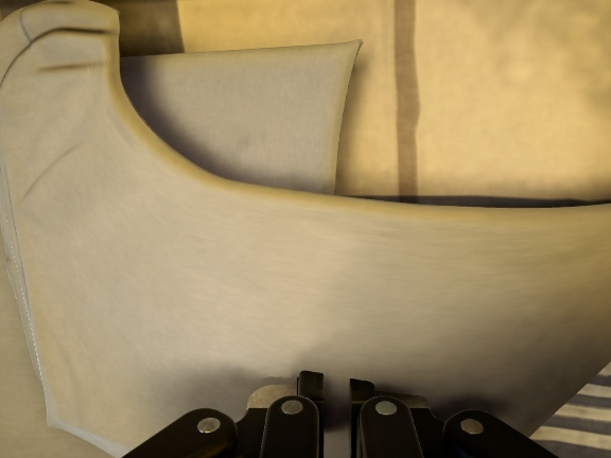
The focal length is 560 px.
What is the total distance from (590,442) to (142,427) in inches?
6.57

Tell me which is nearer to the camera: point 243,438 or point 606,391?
point 243,438

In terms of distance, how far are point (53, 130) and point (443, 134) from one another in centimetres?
11.9

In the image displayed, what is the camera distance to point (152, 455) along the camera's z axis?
0.371 feet

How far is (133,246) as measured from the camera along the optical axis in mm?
152

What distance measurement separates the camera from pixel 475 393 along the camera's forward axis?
0.14 m

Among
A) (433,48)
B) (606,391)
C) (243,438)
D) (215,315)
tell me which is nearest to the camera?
(243,438)

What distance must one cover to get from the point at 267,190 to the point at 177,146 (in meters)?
0.05

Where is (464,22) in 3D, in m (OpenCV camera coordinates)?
(0.048, -0.062, 0.167)

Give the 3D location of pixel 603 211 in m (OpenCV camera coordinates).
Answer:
(0.066, -0.004, 0.121)

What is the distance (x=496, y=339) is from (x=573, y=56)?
94 mm

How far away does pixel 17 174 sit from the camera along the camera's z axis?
0.16 m

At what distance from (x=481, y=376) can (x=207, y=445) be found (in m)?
0.07

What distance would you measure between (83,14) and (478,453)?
0.441 feet

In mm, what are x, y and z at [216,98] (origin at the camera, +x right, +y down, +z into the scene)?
(-25, -38, 160)

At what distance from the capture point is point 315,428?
0.12m

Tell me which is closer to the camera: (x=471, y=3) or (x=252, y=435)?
(x=252, y=435)

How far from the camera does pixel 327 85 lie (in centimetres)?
15.4

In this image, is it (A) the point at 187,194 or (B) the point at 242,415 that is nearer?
(A) the point at 187,194

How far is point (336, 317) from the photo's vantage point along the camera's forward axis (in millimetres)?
135

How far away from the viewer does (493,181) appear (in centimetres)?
18.8

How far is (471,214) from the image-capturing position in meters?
0.12

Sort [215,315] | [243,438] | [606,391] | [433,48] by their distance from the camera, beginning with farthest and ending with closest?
[606,391]
[433,48]
[215,315]
[243,438]
